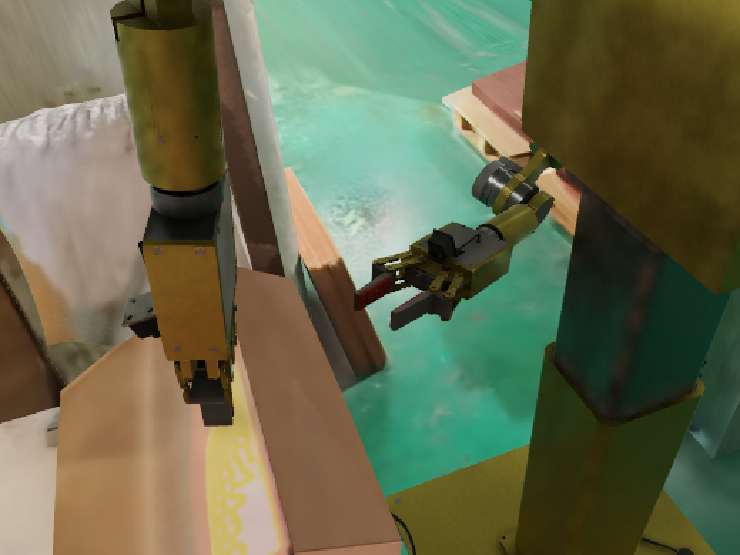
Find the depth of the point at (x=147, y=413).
60.9 cm
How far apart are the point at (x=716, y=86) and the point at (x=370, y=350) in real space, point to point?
144.3 cm
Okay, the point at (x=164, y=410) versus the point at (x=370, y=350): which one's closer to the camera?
the point at (x=164, y=410)
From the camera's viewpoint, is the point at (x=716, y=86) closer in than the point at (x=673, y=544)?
yes
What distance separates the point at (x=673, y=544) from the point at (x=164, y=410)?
99.1 cm
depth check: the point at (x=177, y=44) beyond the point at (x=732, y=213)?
no
